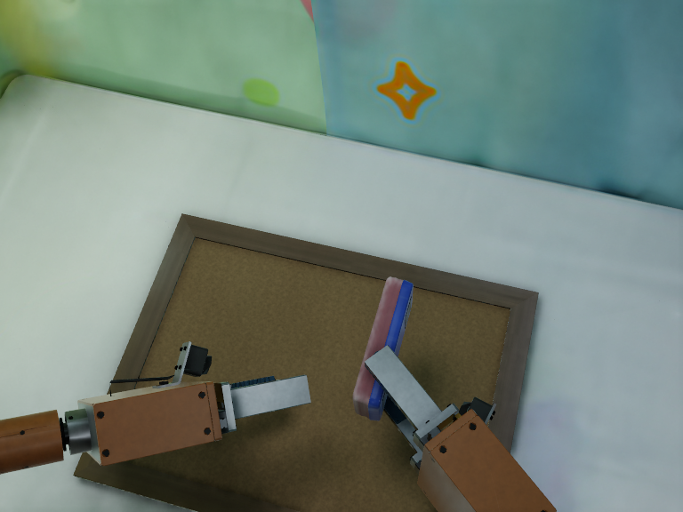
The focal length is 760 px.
Q1. I'm trying to tell which is farther from the camera, the eraser near (x=396, y=321) or the spot at pixel (x=172, y=332).
[A] the eraser near (x=396, y=321)
[B] the spot at pixel (x=172, y=332)
A1. [B] the spot at pixel (x=172, y=332)

Q2. Measure how far the spot at pixel (x=92, y=29) and the eraser near (x=396, y=321) are from each other.
[A] 54 cm
[B] 23 cm
[C] 35 cm
[D] 83 cm
A2. [A] 54 cm

Q3. Tell me: the spot at pixel (x=109, y=404) or the spot at pixel (x=607, y=218), which is nearer the camera?
[A] the spot at pixel (x=109, y=404)
[B] the spot at pixel (x=607, y=218)
A3. [A] the spot at pixel (x=109, y=404)

Q4. Need the closer of the spot at pixel (x=92, y=29) and the spot at pixel (x=622, y=146) to the camera.
[A] the spot at pixel (x=622, y=146)
[B] the spot at pixel (x=92, y=29)
A4. [A] the spot at pixel (x=622, y=146)

Q5. For this photo, is the spot at pixel (x=158, y=244) or the spot at pixel (x=400, y=501) closer to the camera?
[A] the spot at pixel (x=158, y=244)
[B] the spot at pixel (x=400, y=501)
A5. [B] the spot at pixel (x=400, y=501)

Q6. Calculate the distance from the spot at pixel (x=400, y=501) to the spot at pixel (x=607, y=218).
[A] 18 cm
[B] 39 cm
[C] 181 cm
[D] 84 cm
A6. [B] 39 cm

